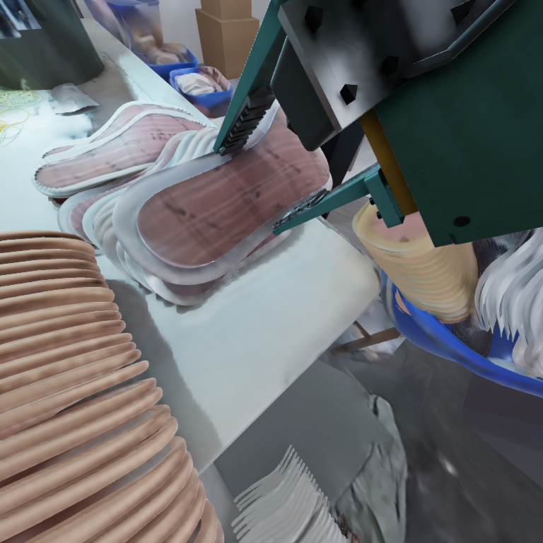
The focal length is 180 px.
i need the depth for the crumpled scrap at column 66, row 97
~13.5in
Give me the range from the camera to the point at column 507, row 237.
~10.3in
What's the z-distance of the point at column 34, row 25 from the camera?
~8.2in
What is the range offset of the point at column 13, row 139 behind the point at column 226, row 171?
~6.5in
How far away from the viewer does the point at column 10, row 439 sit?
~3.4in
